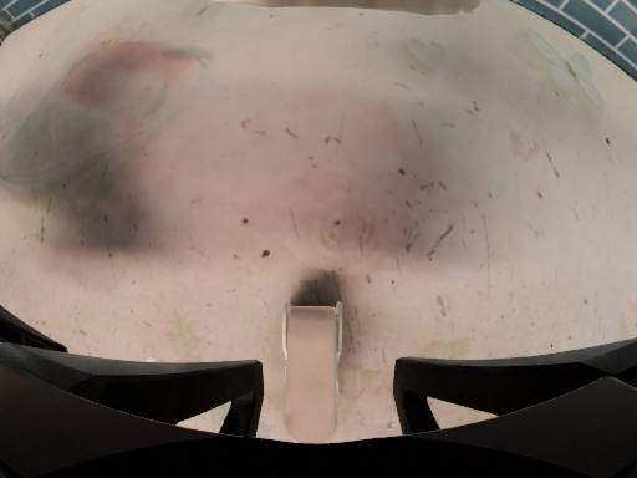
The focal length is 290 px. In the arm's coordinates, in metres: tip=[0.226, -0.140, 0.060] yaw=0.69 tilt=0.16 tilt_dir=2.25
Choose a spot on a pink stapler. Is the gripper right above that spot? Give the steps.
Pink stapler: pixel (304, 365)
Going straight down, the gripper lands at: (325, 361)
Offset right in the picture ≈ -0.008 m
Offset up in the picture ≈ -0.002 m
Picture right, in the arm's axes = (cos(yaw), sin(yaw)) = (cos(0.69), sin(0.69)) = (0.771, 0.637)
Picture up, in the arm's axes = (-sin(yaw), cos(yaw)) = (-0.637, 0.771)
Move = offset right * picture right + offset up * picture up = -0.008 * (0.771, 0.637) + (-0.002) * (-0.637, 0.771) = (-0.005, -0.007) m
Goal = tip + move = (0.226, -0.140) + (-0.005, -0.007) = (0.221, -0.147) m
Length of the move = sqrt((-0.005)^2 + (-0.007)^2) = 0.009 m
Lined up (within 0.02 m)? 0.009 < 0.02, so yes
